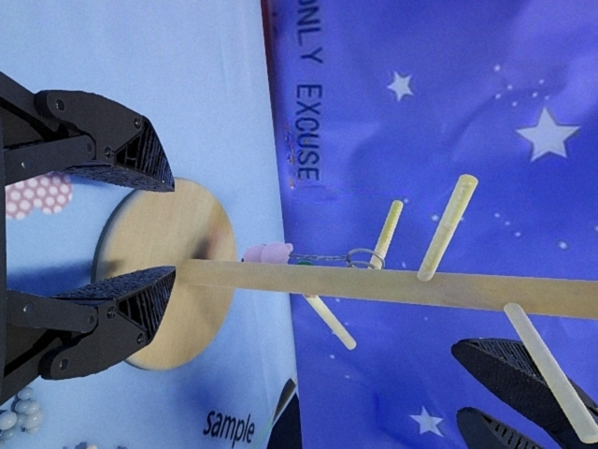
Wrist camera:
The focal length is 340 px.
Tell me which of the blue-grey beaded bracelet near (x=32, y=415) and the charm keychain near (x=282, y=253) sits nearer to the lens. the blue-grey beaded bracelet
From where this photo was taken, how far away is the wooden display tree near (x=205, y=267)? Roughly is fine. 0.25 meters
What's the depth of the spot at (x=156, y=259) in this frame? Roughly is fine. 0.23 meters
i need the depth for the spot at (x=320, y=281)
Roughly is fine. 0.21 meters
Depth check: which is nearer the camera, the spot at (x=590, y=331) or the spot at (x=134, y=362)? the spot at (x=134, y=362)
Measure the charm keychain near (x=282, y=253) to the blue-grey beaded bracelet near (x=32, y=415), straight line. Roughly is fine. 0.16 meters
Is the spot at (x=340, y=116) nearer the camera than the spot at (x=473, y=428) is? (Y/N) N
